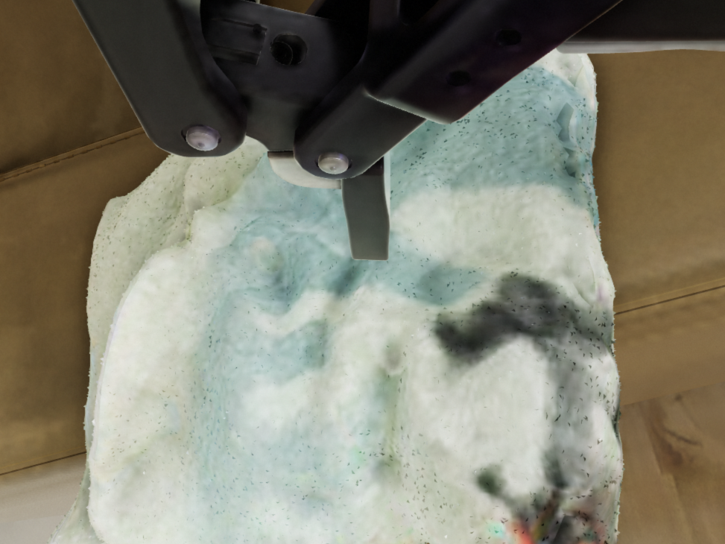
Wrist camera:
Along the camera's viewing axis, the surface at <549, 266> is 18.1 centimetres out.
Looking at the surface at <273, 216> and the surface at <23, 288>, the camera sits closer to the surface at <273, 216>.
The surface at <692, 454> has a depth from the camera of 85.1 centimetres.
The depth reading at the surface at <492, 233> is 19.2 centimetres.
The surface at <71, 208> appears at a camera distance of 26.2 centimetres.
